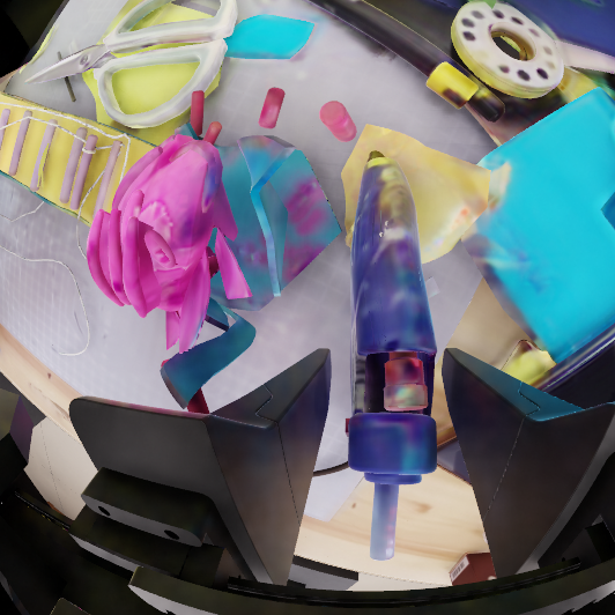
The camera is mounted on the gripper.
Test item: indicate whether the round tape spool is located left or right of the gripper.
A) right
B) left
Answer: A) right
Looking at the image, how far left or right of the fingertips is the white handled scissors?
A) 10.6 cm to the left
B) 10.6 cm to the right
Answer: A) 10.6 cm to the left
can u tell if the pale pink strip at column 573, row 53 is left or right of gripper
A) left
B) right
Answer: B) right
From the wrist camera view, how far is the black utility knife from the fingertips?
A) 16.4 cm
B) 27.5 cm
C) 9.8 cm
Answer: A) 16.4 cm
